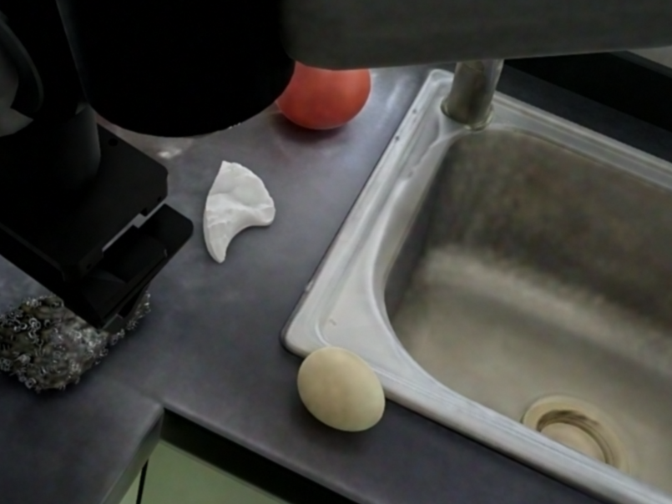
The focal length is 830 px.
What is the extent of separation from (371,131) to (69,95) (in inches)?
18.97

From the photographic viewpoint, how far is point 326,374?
1.556 ft

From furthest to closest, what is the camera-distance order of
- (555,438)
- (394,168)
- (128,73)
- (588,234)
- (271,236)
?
(588,234)
(555,438)
(394,168)
(271,236)
(128,73)

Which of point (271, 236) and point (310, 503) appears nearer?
point (310, 503)

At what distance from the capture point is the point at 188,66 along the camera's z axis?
0.683ft

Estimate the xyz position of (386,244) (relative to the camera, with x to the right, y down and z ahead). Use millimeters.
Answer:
(37, -5, 617)

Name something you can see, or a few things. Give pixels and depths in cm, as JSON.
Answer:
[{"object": "pale egg", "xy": [355, 397], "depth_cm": 47.1}, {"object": "dark grey scourer", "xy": [29, 330], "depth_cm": 46.1}, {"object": "crumpled white tissue", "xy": [238, 207], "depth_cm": 57.7}]

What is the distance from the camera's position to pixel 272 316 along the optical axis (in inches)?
21.51

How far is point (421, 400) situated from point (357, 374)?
6.5 cm

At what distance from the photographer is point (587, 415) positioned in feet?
2.503

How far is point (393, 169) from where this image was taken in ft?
2.218

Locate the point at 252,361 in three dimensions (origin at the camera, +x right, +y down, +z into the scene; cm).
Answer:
(-5.2, 6.8, 51.7)

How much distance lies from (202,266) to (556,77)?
0.451 m

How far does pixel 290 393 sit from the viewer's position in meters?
0.508

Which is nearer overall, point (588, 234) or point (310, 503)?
point (310, 503)

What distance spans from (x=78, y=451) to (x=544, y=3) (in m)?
0.346

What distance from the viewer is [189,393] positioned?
489 mm

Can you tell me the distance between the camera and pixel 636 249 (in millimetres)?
800
